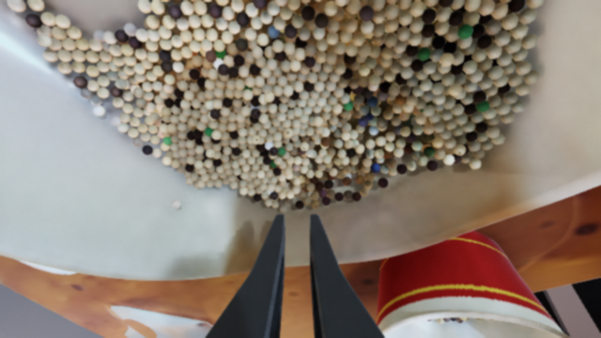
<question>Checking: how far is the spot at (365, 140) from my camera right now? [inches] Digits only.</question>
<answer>7.1</answer>
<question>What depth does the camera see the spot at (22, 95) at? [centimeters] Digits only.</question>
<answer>14.0</answer>
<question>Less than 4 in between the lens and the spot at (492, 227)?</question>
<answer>no</answer>
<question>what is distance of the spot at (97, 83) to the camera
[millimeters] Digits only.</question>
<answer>155</answer>
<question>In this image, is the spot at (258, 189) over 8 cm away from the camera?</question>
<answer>yes</answer>
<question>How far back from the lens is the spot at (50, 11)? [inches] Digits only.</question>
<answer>5.2</answer>
